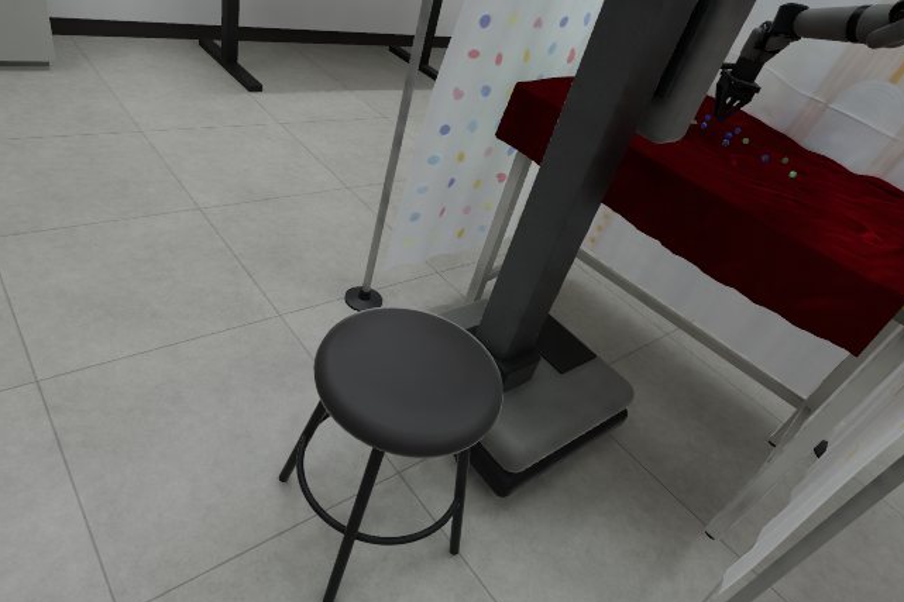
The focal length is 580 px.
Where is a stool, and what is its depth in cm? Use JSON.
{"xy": [411, 374], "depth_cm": 94.0}
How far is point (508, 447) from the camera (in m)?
1.249
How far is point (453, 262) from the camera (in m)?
2.091
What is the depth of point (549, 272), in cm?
116.9
